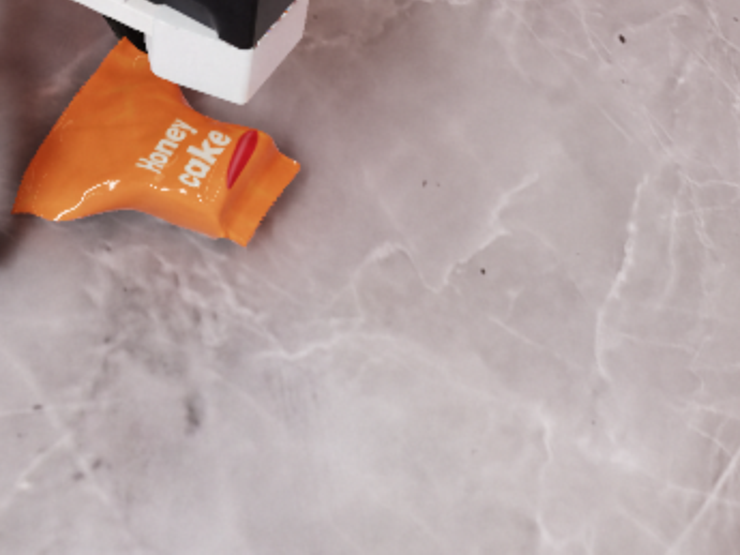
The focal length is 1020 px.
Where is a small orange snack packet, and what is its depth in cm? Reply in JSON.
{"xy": [125, 133], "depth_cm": 32.5}
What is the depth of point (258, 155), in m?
0.322
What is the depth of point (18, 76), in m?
0.352
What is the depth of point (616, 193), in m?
0.370
